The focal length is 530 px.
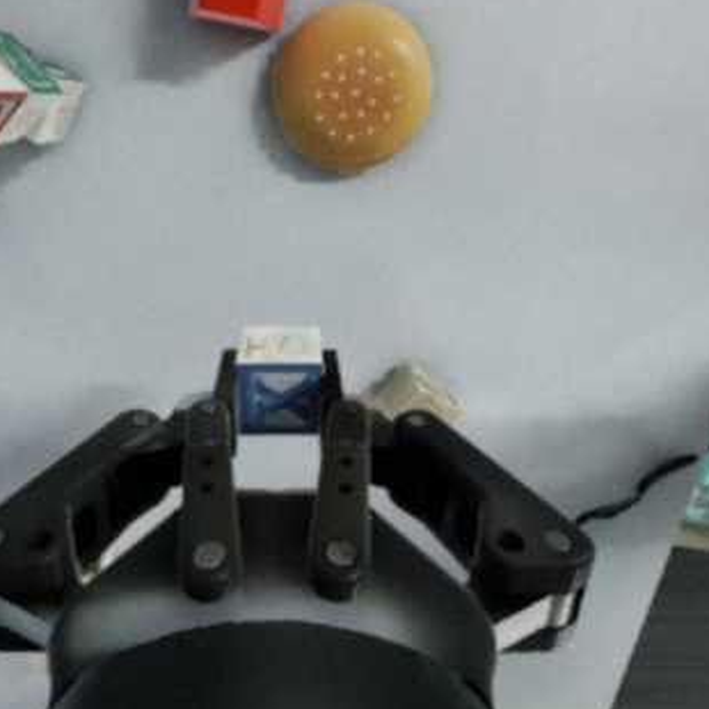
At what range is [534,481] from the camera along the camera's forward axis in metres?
0.364

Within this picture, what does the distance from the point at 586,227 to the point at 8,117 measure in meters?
0.271

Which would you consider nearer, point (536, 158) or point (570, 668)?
point (536, 158)

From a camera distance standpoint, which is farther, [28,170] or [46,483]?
[28,170]

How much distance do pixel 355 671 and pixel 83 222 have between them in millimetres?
251

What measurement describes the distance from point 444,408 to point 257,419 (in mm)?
132

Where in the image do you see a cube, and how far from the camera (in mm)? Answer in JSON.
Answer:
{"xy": [282, 380], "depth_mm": 182}

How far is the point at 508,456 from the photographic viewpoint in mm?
353

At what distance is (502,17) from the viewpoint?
9.32 inches

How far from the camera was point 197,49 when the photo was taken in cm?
22.3

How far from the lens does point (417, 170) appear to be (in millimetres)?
263

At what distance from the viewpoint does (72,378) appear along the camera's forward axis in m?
0.289

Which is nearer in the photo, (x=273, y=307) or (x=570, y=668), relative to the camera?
(x=273, y=307)

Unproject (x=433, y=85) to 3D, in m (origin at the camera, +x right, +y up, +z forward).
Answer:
(0.035, 0.128, 0.246)

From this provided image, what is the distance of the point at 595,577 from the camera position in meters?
0.410

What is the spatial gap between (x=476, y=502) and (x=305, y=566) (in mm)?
46

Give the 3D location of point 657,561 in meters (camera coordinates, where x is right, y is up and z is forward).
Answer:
(0.198, -0.134, 0.409)

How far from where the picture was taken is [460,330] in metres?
0.308
